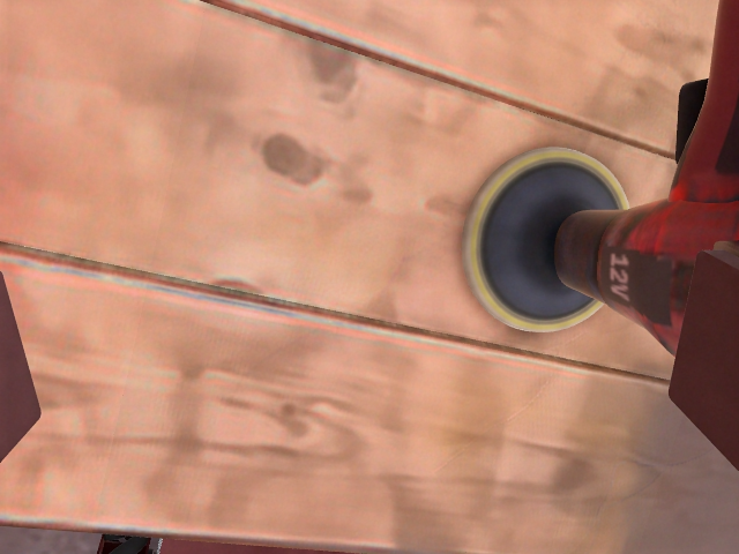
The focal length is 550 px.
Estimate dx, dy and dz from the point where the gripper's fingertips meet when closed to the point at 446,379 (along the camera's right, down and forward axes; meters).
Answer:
(0.043, 0.046, 0.216)

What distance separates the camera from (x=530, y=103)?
277 millimetres

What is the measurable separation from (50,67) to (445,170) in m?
0.178

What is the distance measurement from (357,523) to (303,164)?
191 millimetres

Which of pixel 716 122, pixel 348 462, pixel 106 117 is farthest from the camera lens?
pixel 348 462

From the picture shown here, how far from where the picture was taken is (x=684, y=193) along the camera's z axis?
174 mm

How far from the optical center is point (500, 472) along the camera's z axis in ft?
1.022

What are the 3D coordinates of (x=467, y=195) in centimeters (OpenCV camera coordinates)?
(4.9, -4.1, 27.8)

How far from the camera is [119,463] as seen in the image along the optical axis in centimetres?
25.9

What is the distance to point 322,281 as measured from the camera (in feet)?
0.877

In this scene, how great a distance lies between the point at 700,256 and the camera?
0.073m

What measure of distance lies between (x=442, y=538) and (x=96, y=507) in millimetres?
182

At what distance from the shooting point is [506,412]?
306 millimetres

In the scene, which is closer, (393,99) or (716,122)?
(716,122)

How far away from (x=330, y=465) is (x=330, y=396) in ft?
0.125

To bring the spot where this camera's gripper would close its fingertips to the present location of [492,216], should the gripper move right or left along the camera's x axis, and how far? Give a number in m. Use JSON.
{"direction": "right", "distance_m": 0.064}

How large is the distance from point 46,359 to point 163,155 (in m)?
0.104

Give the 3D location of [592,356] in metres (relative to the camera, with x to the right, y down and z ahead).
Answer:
(0.128, 0.045, 0.313)

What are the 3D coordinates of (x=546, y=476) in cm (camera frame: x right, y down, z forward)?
(10.3, 11.6, 32.0)

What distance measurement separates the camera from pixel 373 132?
261 mm

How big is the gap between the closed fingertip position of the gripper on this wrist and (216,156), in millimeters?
192

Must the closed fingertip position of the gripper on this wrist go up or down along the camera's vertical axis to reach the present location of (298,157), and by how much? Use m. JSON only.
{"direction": "up", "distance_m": 0.064}

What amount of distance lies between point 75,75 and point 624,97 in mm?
264

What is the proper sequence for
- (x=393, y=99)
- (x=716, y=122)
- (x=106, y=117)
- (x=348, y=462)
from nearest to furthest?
(x=716, y=122) < (x=106, y=117) < (x=393, y=99) < (x=348, y=462)

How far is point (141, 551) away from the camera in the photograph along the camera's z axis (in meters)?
0.923

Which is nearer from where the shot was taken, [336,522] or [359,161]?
[359,161]

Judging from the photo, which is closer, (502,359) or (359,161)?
(359,161)
